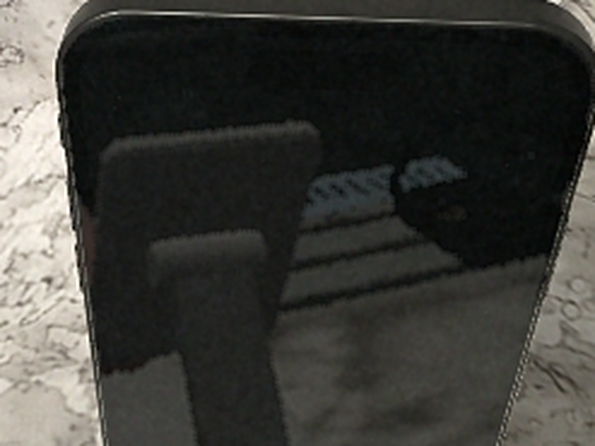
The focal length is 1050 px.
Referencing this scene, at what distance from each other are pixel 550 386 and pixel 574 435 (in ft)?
0.045

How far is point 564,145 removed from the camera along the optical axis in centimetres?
14.4

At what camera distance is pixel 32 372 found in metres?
0.296

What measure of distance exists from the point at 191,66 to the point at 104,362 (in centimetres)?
6.5

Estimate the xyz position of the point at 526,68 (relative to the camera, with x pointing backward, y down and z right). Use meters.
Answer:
(-0.135, -0.019, 0.028)

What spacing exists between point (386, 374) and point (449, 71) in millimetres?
62

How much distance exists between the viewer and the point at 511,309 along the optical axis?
0.546 ft

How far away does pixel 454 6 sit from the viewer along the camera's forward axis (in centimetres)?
13.2

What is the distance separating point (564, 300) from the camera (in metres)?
0.312

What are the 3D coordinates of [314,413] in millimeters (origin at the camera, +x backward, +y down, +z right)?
(-187, 33, 3)

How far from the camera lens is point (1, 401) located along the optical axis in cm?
29.2

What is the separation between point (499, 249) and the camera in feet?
0.516

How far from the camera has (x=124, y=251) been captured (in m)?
0.160

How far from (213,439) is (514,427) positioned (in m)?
0.126

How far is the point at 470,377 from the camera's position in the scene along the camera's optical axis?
0.584 feet

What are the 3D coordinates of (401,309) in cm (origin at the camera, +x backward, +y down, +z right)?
(-16.7, 1.3, 1.6)
